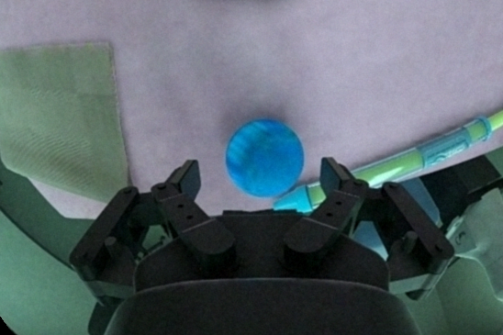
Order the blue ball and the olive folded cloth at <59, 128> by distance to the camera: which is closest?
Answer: The blue ball.
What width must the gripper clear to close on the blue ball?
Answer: 5.9 cm.
